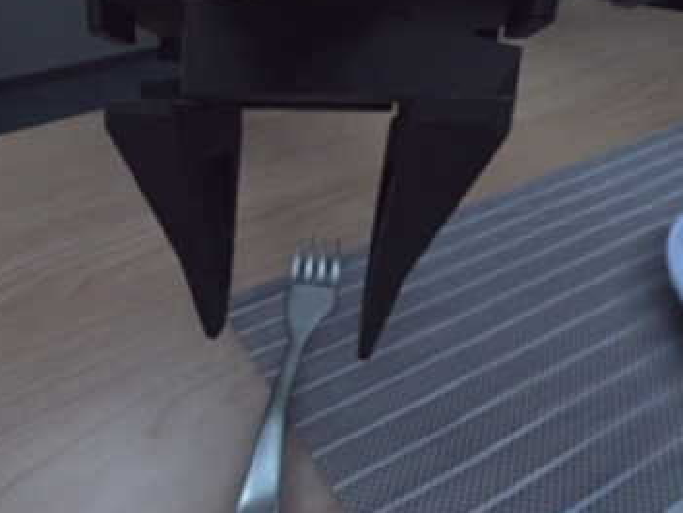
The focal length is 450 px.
Euclidean distance the silver fork located at (267, 465) to point (49, 475): 82 mm
distance camera to the silver fork located at (267, 465): 147 mm
estimated depth of point (107, 417): 163 mm
point (209, 488) vs point (196, 64) nearer: point (196, 64)
point (49, 475) distance to camera: 143 mm
point (583, 244) depth estimate: 268 mm
